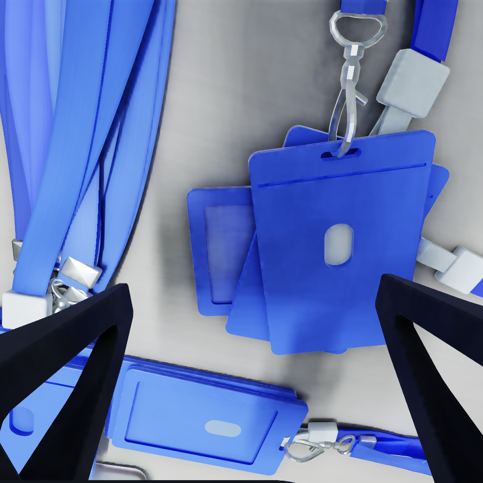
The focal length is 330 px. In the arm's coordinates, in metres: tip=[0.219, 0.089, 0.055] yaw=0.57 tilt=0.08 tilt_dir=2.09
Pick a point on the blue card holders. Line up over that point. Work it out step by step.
Blue card holders: pixel (337, 235)
Spot straight below the gripper: (251, 249)
Gap right in the image ≈ 0.036 m
Gap up in the image ≈ 0.009 m
Image right, in the arm's axes = (cos(yaw), sin(yaw)) = (cos(0.57), sin(0.57)) = (0.842, 0.540)
Image up, in the arm's axes = (-sin(yaw), cos(yaw)) = (-0.540, 0.842)
Move = gap right × image right + gap up × image up = 0.036 × (0.842, 0.540) + 0.009 × (-0.540, 0.842) = (0.025, 0.027) m
Target = tip + move = (0.219, 0.089) + (0.025, 0.027) = (0.244, 0.116) m
Length of the move = √(0.025² + 0.027²) = 0.037 m
Lined up before moving (within 0.02 m)? 0.037 ≥ 0.02, so no
